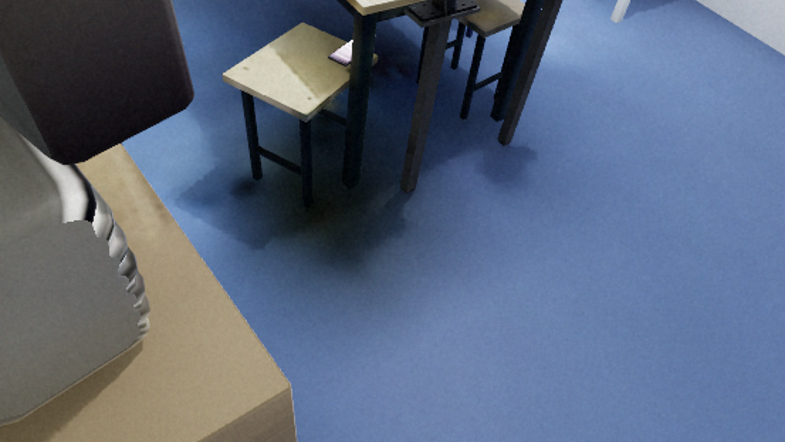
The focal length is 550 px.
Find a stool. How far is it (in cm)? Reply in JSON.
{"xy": [278, 76], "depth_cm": 166.0}
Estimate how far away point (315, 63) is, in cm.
173.3
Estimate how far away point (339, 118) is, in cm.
201.5
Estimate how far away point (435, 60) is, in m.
1.611
